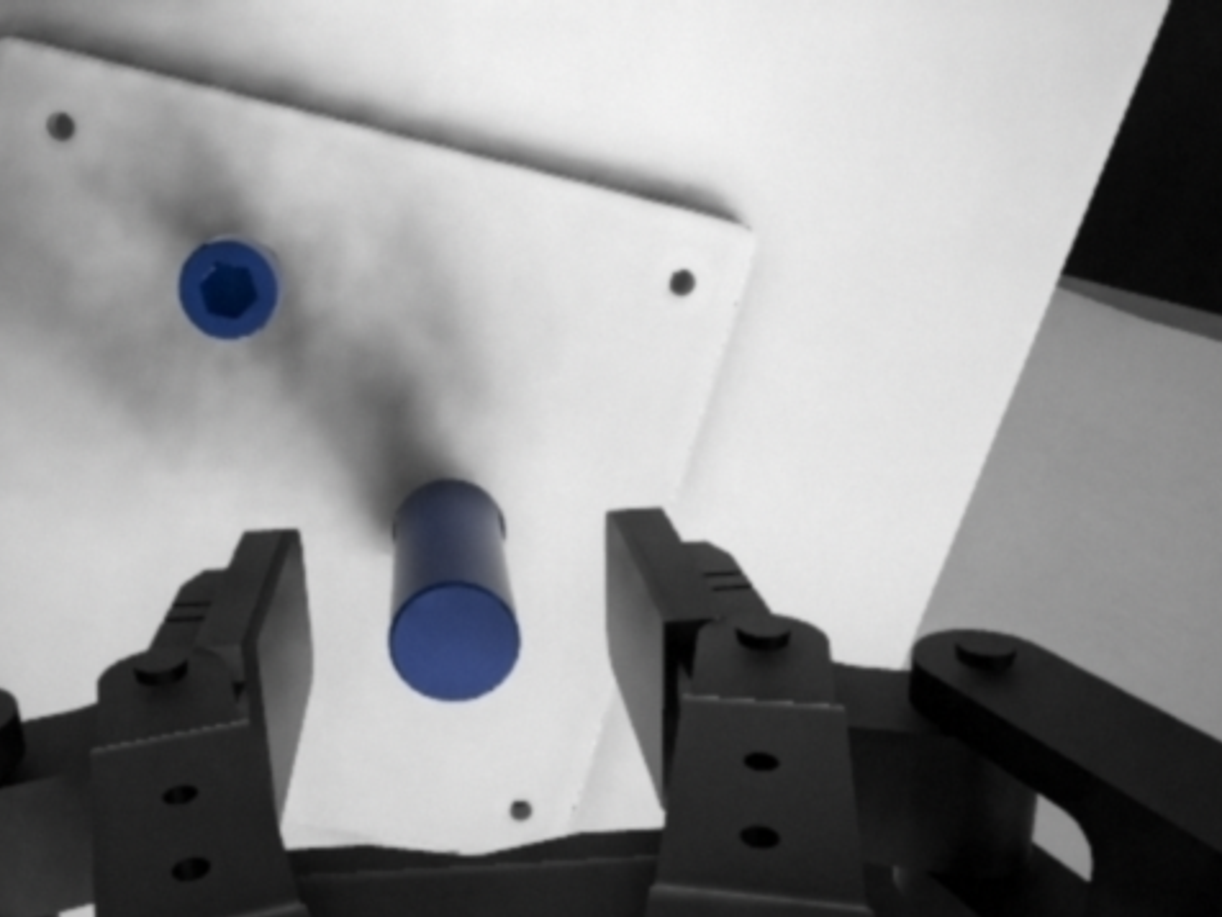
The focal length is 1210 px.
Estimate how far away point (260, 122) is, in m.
0.17
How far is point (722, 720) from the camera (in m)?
0.09
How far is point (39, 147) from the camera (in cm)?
16.8
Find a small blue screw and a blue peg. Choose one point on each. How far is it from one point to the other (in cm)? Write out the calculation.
Small blue screw: pixel (227, 270), depth ≈ 15.9 cm
Blue peg: pixel (453, 532), depth ≈ 16.2 cm
Offset across the image ≈ 4.6 cm
Depth offset = 16.2 - 15.9 = 0.3 cm
Distance = √(offset across the image² + depth offset²) = √(4.6² + 0.3²) = 4.6 cm
